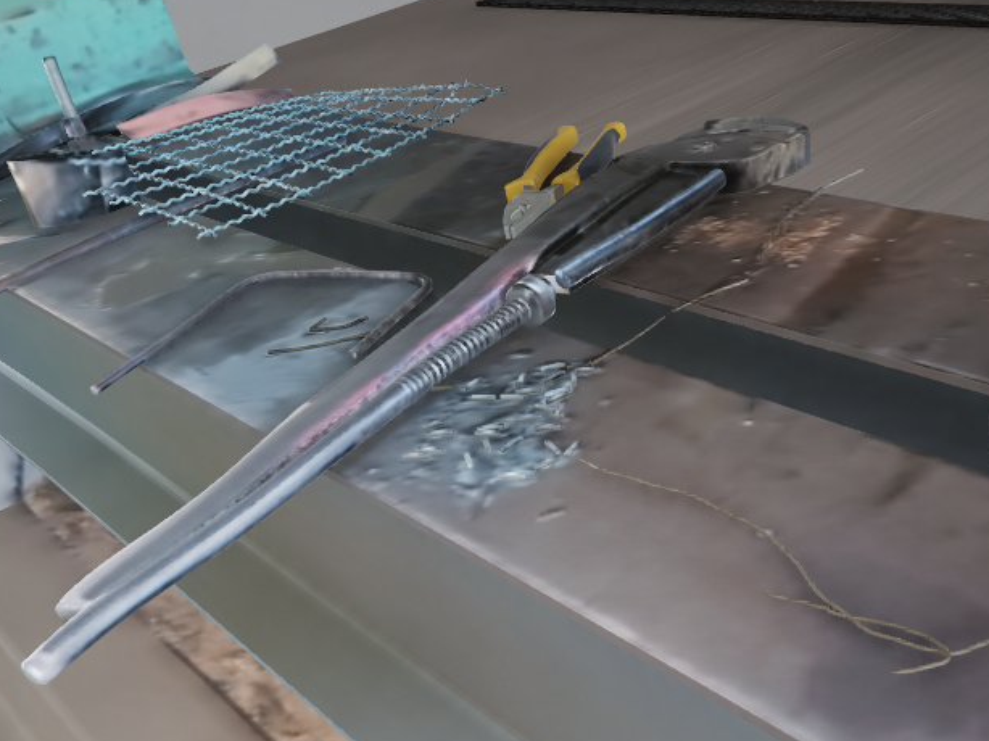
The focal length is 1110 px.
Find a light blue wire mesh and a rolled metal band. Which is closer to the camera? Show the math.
Light blue wire mesh: at (356, 94), depth ≈ 113.5 cm
Rolled metal band: at (44, 179), depth ≈ 89.9 cm
Comparison: 89.9 < 113.5
Closer: rolled metal band
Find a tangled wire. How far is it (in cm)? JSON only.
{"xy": [936, 651], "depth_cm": 35.3}
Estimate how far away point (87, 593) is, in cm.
43.8
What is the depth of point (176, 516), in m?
0.48
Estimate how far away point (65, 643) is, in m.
0.41
